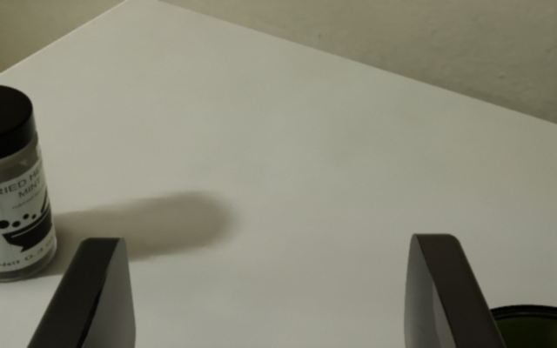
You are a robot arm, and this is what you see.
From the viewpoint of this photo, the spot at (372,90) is 0.491 meters away.
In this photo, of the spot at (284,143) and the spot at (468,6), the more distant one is the spot at (468,6).
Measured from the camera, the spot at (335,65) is 0.515 meters away.
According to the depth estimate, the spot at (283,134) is 0.440 meters from the camera.
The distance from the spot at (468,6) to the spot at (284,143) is 0.247 meters.
